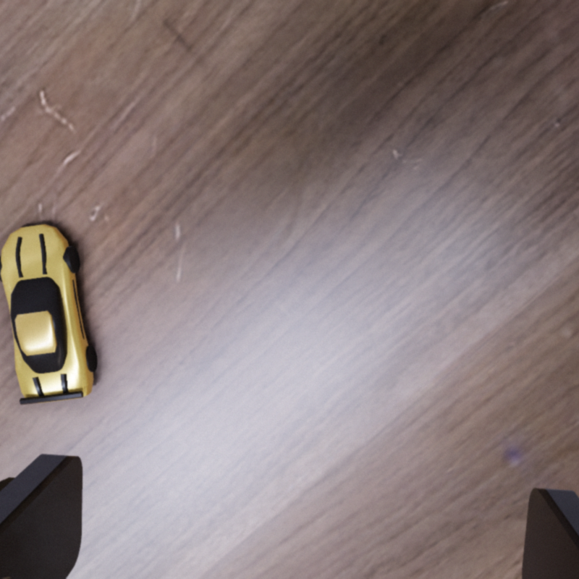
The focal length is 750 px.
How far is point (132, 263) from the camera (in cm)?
31.2
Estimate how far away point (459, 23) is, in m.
0.290
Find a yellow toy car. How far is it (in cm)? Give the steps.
Pixel: (37, 279)
Endpoints: (31, 226), (62, 400)
Apparent span = sqrt((62 - 31)**2 + (400 - 226)**2) = 177 px
Real span ~ 7.2 cm
Distance from the camera = focal length * real span / apparent span = 750 * 7.2 / 177 = 30.5 cm
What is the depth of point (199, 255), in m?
0.310
